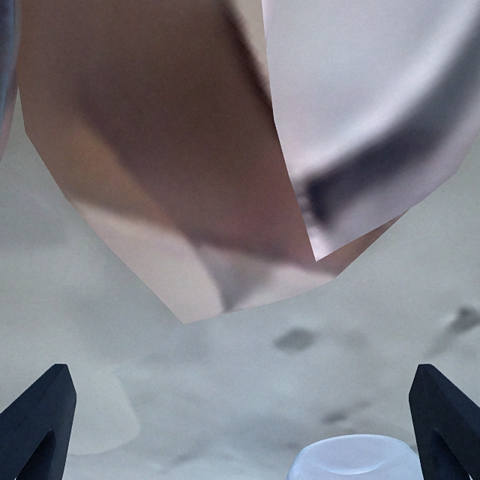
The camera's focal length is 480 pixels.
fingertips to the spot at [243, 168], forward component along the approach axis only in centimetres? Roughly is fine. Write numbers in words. four centimetres
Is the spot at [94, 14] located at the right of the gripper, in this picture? no
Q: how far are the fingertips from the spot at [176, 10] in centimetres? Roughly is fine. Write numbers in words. nine centimetres
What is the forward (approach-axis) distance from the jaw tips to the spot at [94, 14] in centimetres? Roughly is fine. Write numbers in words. three centimetres
